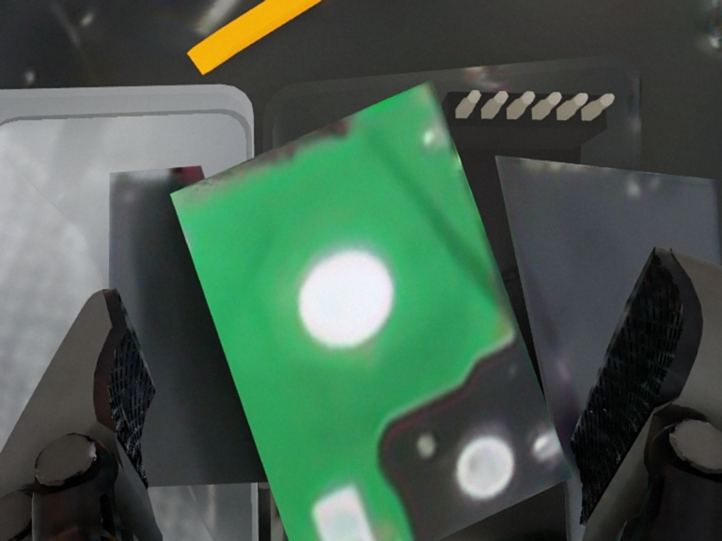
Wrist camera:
1. For the green hard drive at (x=320, y=292) and the yellow-orange flat bar at (x=229, y=35), whose distance to the camera is larger?
(A) the yellow-orange flat bar
(B) the green hard drive
A
2. For the point at (x=624, y=430) and the point at (x=375, y=249), whose distance to the camera is larger?
(A) the point at (x=624, y=430)
(B) the point at (x=375, y=249)
B
3. For the point at (x=693, y=471) and the point at (x=249, y=281), whose distance to the camera is larger?
(A) the point at (x=693, y=471)
(B) the point at (x=249, y=281)
B
4. For the point at (x=405, y=322) and the point at (x=23, y=517), whose distance to the camera is larger?
(A) the point at (x=405, y=322)
(B) the point at (x=23, y=517)
A
5. i need the depth for the point at (x=495, y=458)
(A) 13 centimeters
(B) 7 centimeters
A
6. How far apart, point to point, are the yellow-orange flat bar at (x=229, y=35) and the point at (x=23, y=517)?
(A) 16 centimeters
(B) 31 centimeters
(C) 118 centimeters
(D) 61 centimeters
A
